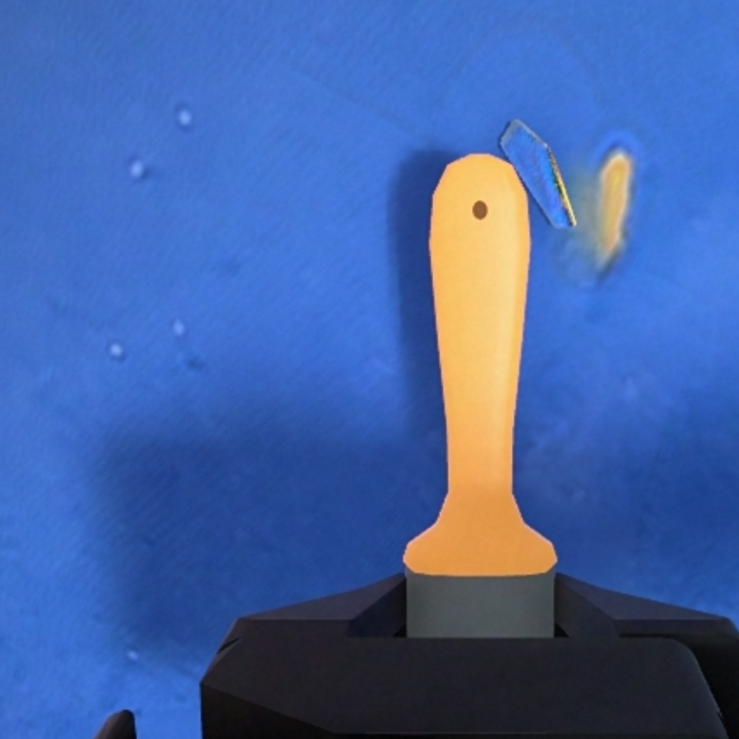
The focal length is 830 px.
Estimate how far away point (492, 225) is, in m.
0.169
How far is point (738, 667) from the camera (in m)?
0.124
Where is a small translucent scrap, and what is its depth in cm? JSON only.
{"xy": [518, 141], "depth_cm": 19.6}
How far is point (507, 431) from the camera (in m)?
0.180
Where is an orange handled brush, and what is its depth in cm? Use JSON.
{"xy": [469, 551], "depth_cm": 18.4}
